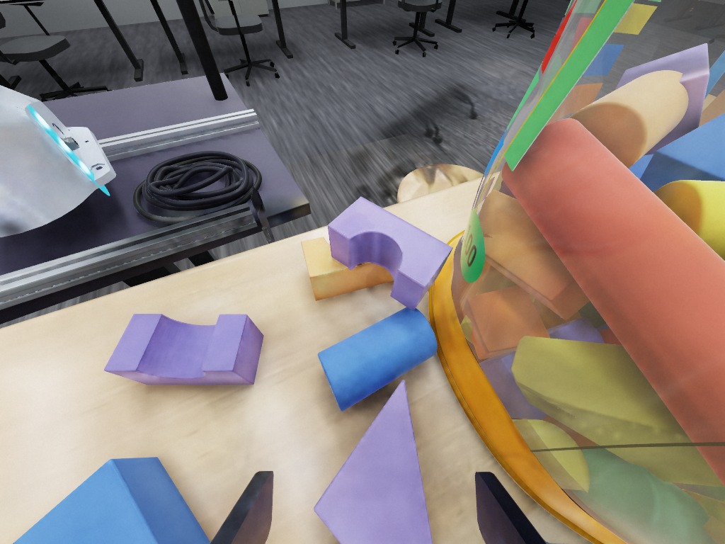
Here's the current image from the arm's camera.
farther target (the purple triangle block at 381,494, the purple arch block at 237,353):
The purple arch block
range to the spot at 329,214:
1751 mm
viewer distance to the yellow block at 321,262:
199 mm
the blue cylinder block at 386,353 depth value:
161 mm
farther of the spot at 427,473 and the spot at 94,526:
The spot at 427,473
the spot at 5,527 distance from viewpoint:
141 mm
